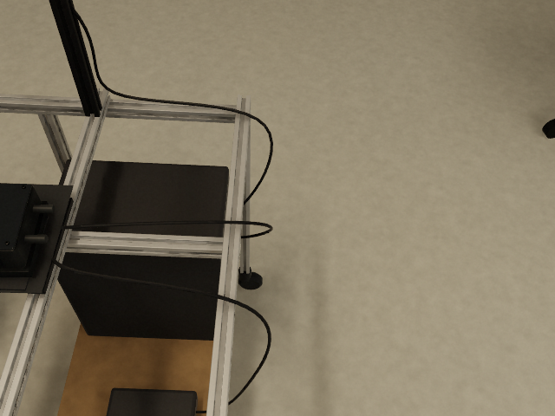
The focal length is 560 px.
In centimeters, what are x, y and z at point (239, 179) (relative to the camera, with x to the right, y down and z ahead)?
(-4.9, -3.7, 73.5)

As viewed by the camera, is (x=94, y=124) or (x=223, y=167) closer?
(x=94, y=124)

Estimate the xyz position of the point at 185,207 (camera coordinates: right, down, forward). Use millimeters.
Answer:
(-134, -1, 816)

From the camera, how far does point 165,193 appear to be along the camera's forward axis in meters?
0.83

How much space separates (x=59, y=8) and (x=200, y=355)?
24.04 inches

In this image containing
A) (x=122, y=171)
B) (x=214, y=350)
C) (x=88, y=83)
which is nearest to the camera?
(x=214, y=350)

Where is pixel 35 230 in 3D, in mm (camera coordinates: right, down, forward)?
(-272, 25, 634)

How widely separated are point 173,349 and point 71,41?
1.818ft

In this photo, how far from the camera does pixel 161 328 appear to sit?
38.19 inches

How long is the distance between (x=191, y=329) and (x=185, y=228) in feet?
0.84

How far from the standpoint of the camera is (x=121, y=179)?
842 millimetres

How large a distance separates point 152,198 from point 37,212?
217 mm

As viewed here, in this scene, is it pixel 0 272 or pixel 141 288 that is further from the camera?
pixel 141 288

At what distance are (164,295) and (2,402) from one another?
335 mm

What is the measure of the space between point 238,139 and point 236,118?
0.133 feet

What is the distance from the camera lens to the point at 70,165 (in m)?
0.74

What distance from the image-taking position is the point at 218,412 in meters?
0.56

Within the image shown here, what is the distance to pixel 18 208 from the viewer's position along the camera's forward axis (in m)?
0.60

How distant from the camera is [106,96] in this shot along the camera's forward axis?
0.82m

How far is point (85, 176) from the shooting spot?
74.4 centimetres

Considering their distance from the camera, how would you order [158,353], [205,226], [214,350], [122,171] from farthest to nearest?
[158,353] → [122,171] → [205,226] → [214,350]

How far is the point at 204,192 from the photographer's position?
0.83 m

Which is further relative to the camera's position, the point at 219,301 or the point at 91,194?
the point at 91,194
